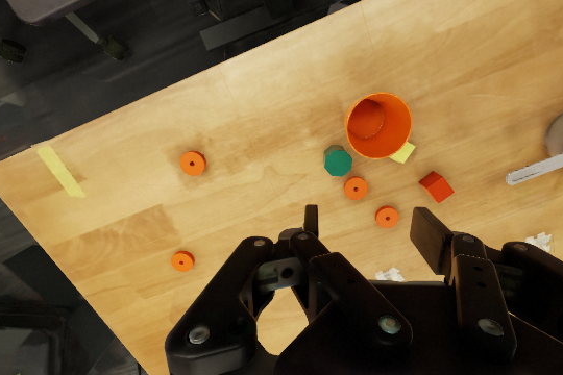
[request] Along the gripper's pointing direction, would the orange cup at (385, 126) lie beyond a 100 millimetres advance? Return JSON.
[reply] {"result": true}
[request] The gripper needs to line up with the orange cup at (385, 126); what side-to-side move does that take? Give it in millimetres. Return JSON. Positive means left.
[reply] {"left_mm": -73}
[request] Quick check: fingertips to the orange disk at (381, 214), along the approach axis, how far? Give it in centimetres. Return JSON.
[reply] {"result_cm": 24.7}
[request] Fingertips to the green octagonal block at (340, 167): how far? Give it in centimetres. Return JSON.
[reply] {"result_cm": 21.9}
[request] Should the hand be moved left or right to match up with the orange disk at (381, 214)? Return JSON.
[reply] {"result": "right"}
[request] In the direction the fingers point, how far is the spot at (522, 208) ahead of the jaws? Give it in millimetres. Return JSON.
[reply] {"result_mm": 263}
